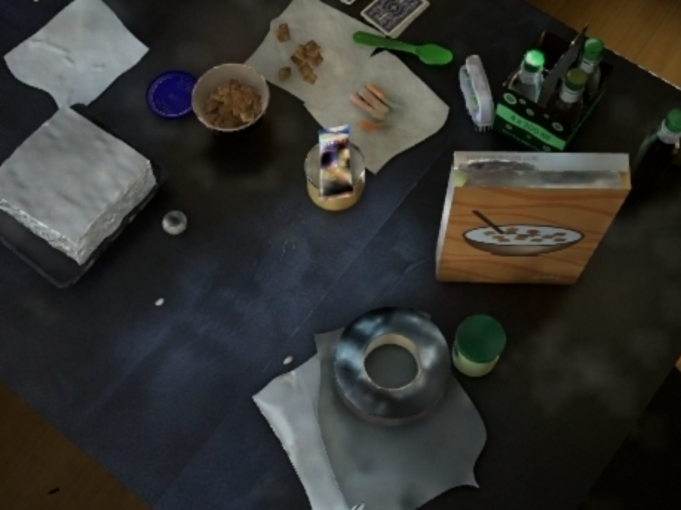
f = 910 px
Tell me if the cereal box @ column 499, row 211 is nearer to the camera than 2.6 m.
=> Yes.
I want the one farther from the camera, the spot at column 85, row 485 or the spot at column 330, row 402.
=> The spot at column 85, row 485 is the more distant one.
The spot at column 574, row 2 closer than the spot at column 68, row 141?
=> No.
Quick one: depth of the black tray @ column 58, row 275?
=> Estimated at 1.27 m.
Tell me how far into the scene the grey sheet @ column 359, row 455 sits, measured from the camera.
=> Roughly 1.18 m.
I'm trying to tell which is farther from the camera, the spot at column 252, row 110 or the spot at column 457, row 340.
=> My answer is the spot at column 252, row 110.
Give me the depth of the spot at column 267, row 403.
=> About 1.21 m.
